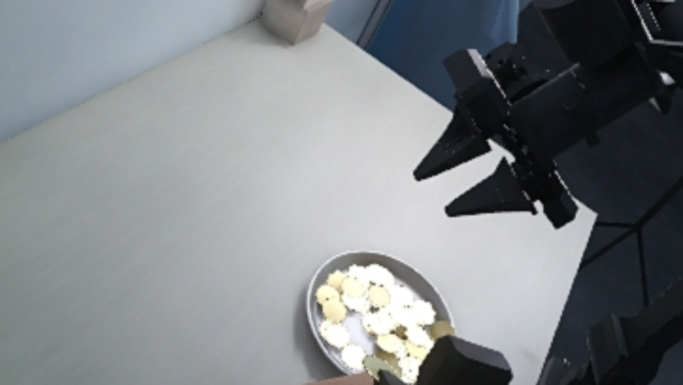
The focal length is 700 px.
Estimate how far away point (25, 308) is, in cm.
68.7
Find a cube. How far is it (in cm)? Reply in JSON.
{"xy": [291, 25], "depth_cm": 120.1}
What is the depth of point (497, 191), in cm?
60.9
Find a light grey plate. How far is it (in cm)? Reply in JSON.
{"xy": [344, 265], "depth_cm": 91.1}
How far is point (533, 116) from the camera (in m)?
0.563
